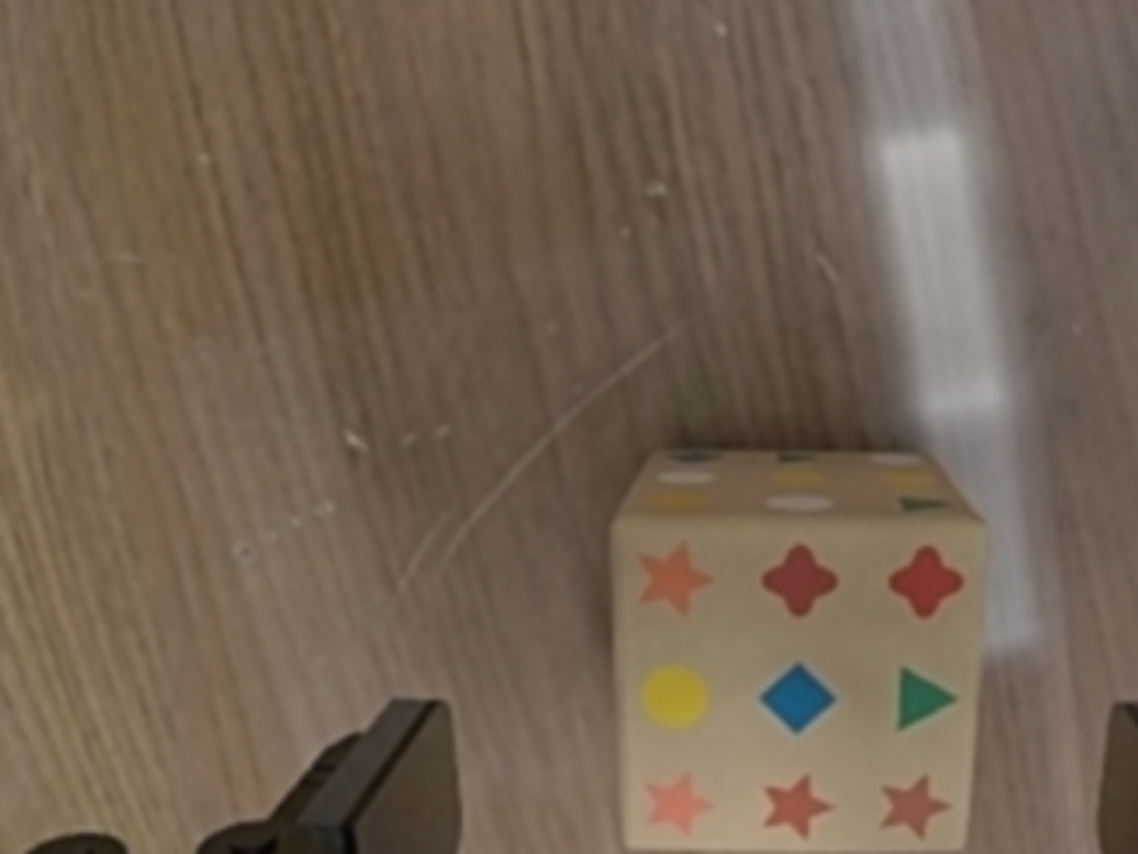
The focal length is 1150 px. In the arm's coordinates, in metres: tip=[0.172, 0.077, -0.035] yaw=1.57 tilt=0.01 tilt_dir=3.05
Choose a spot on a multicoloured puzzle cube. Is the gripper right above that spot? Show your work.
Multicoloured puzzle cube: pixel (793, 652)
Going straight down, the gripper lands at: (778, 682)
Error right in the picture ≈ 0.002 m
Error up in the picture ≈ 0.005 m
Picture right, in the arm's axes = (cos(yaw), sin(yaw)) = (cos(1.57), sin(1.57)) = (0.001, 1.000)
Picture up, in the arm's axes = (-sin(yaw), cos(yaw)) = (-1.000, 0.001)
Move = error right × picture right + error up × picture up = 0.002 × (0.001, 1.000) + 0.005 × (-1.000, 0.001) = (-0.005, 0.002) m
Goal = tip + move = (0.172, 0.077) + (-0.005, 0.002) = (0.167, 0.079) m
Length of the move = √((-0.005)² + 0.002²) = 0.005 m
Lined up (within 0.02 m)? 0.005 < 0.02, so yes
